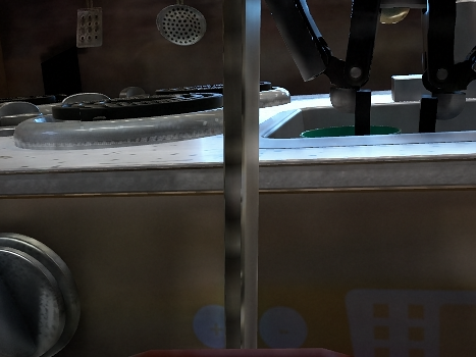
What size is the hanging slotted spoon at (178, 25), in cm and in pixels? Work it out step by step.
Actual span ≈ 4.7 cm
Edge pixels: (157, 25), (205, 25)
Span in pixels = 205 − 157 = 48 px
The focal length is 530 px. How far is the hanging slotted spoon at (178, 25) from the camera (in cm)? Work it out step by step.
Distance from the camera = focal length × actual span / span in pixels = 530 × 4.7 / 48 = 51.9 cm
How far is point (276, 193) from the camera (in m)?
0.188
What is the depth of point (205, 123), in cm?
26.7
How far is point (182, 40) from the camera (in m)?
0.513
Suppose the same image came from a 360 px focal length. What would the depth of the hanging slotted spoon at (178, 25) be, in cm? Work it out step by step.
Distance from the camera = focal length × actual span / span in pixels = 360 × 4.7 / 48 = 35.2 cm
